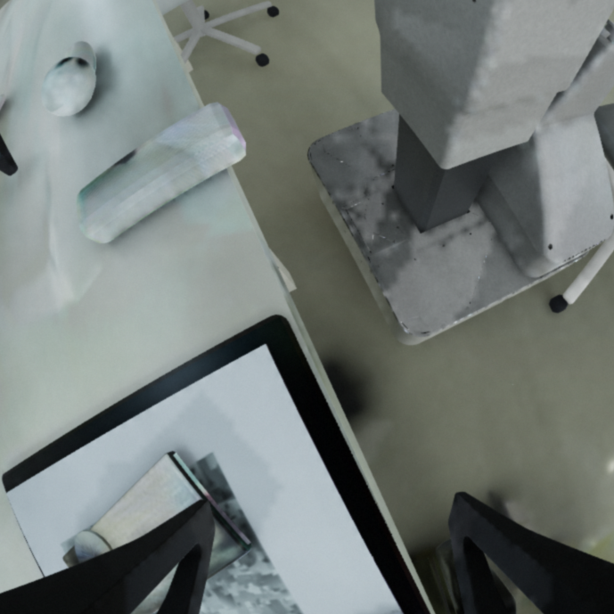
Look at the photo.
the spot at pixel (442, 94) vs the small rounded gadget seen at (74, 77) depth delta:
6.8 centimeters
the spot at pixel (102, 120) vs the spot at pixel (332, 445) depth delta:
8.9 centimeters
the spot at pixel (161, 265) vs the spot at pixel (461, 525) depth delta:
14.4 centimeters
